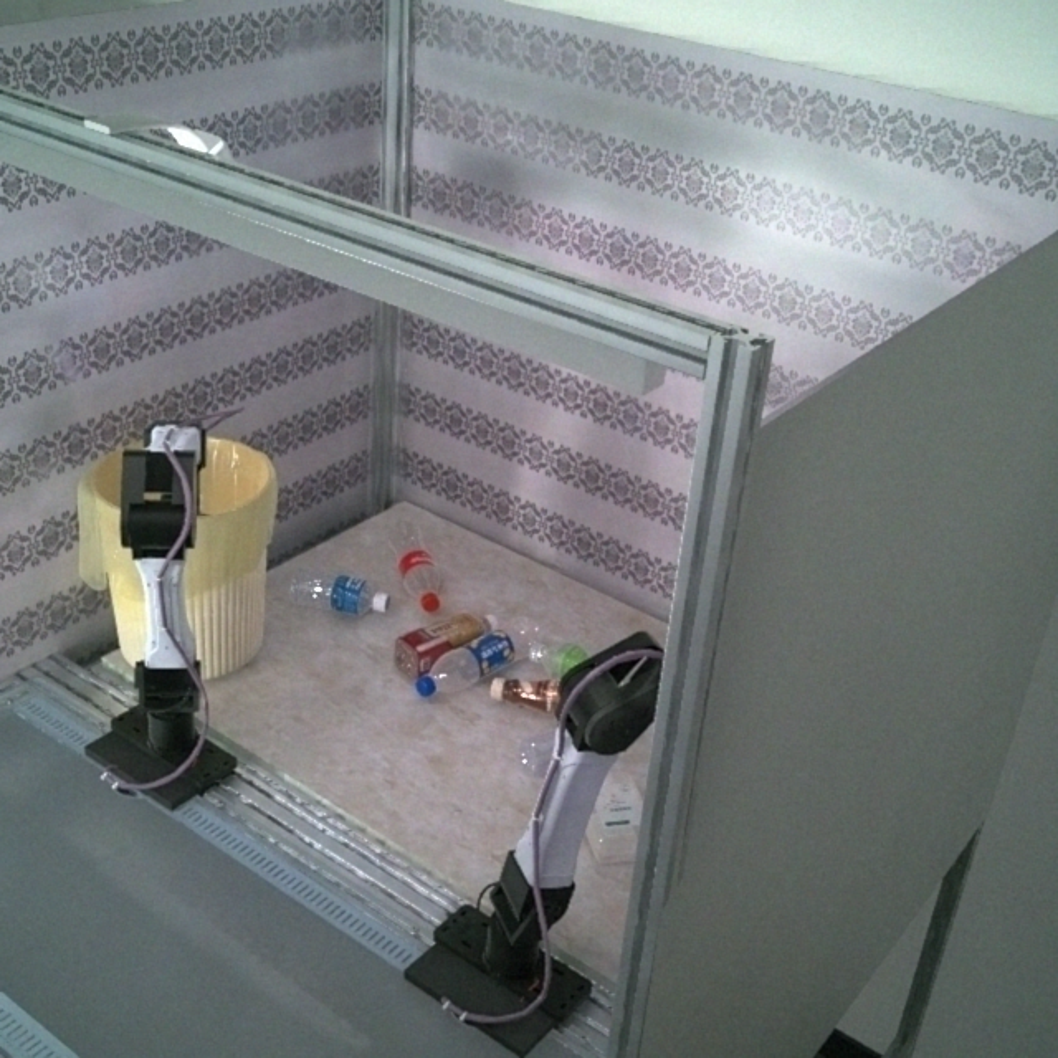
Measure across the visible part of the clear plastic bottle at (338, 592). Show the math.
Real span ≈ 14.4 cm
Opposite edges: (291, 583), (376, 600)
Span in the image = √((376 − 291)² + (600 − 583)²) = 87 px
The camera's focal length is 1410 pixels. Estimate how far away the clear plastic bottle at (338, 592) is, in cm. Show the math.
Distance from the camera = focal length × real span / span in the image = 1410 × 14.4 / 87 = 233.4 cm
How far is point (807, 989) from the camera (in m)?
1.57
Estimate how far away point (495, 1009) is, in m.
1.64
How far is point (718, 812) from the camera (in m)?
1.12
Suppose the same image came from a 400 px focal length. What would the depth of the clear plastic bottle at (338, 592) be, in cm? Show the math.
Distance from the camera = focal length × real span / span in the image = 400 × 14.4 / 87 = 66.2 cm
